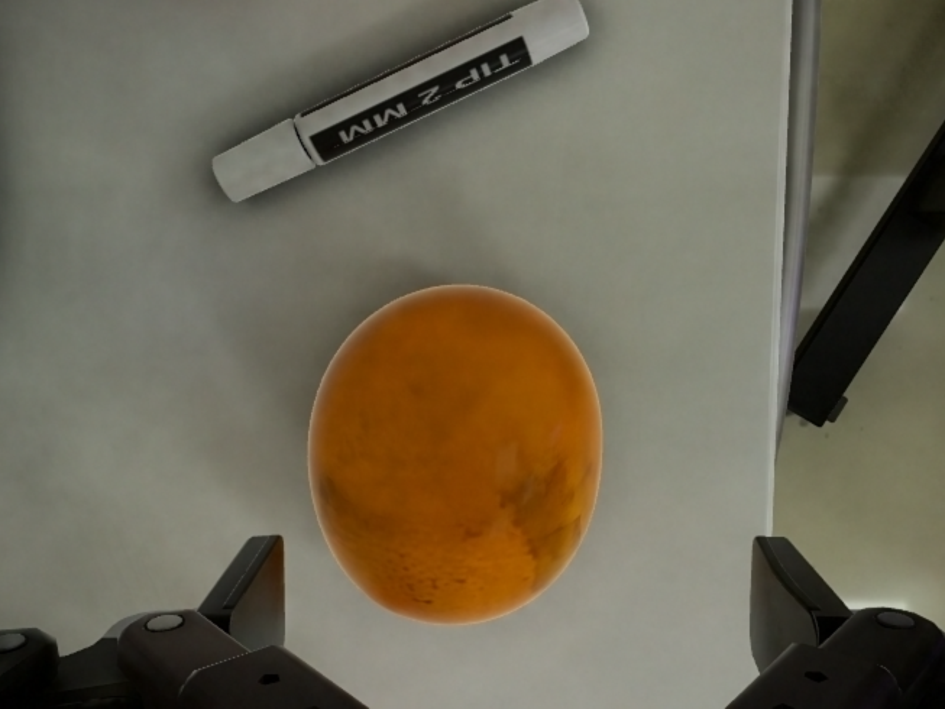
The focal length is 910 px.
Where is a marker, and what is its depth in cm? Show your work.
Location: (533, 38)
Opposite edges: (301, 143), (582, 10)
Size in pixels = √((582 − 301)² + (143 − 10)²) = 311 px
True size ≈ 9.2 cm
Depth = focal length × true size ÷ size in pixels = 910 × 9.2 ÷ 311 = 26.9 cm
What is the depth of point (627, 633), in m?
0.302
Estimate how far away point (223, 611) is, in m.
0.132
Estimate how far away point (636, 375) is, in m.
0.294
